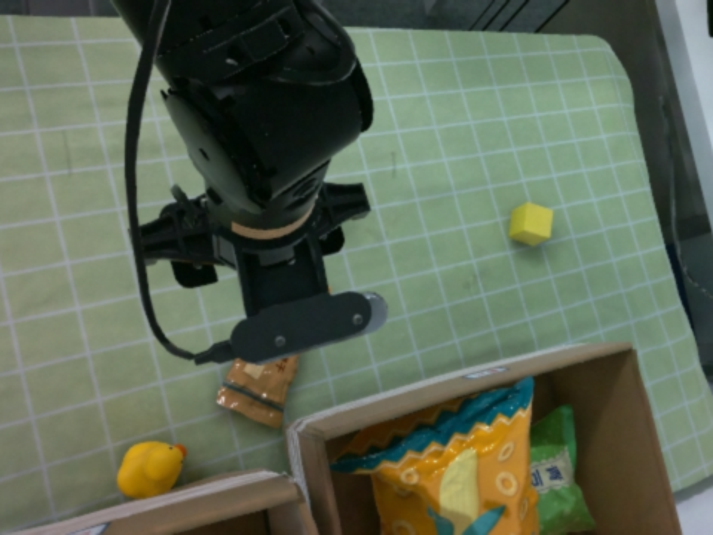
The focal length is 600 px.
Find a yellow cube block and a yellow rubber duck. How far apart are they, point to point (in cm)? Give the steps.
Yellow cube block: pixel (525, 231), depth: about 66.8 cm
Yellow rubber duck: pixel (156, 473), depth: about 47.4 cm
Offset across the image: about 37.8 cm
Depth offset = 66.8 - 47.4 = 19.4 cm
Straight-line distance = sqrt(offset across the image^2 + depth offset^2) = sqrt(37.8^2 + 19.4^2) = 42.5 cm
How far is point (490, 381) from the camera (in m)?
0.485
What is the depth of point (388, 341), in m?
0.615
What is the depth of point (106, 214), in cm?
53.0
